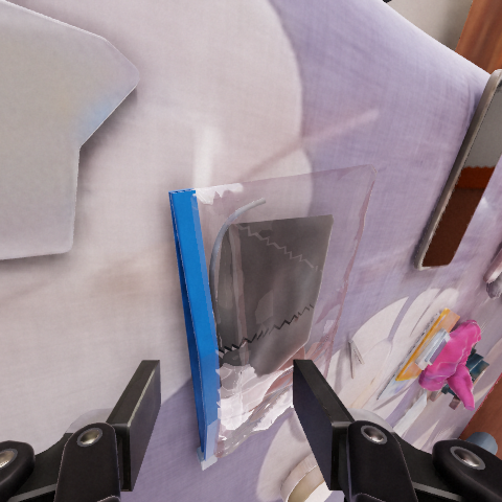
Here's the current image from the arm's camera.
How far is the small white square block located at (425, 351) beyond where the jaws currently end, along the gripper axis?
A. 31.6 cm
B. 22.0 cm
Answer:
B. 22.0 cm
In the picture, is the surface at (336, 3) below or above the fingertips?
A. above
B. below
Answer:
A. above
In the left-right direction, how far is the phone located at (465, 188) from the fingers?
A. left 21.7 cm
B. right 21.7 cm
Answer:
B. right 21.7 cm
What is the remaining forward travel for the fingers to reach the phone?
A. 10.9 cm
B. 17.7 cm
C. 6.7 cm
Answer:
A. 10.9 cm
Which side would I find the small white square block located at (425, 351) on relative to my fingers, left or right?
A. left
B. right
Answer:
B. right
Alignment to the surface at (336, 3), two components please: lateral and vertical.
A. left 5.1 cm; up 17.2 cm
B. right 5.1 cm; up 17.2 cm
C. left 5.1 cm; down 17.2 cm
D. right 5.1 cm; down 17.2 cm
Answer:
B. right 5.1 cm; up 17.2 cm
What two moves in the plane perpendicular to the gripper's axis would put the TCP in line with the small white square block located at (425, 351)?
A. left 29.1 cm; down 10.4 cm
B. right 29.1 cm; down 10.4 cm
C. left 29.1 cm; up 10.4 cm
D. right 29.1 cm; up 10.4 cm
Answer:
B. right 29.1 cm; down 10.4 cm
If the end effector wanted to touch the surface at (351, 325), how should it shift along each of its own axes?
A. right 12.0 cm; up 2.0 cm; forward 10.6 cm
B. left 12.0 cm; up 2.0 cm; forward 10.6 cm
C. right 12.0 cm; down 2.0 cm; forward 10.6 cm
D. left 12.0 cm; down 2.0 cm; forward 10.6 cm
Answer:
C. right 12.0 cm; down 2.0 cm; forward 10.6 cm
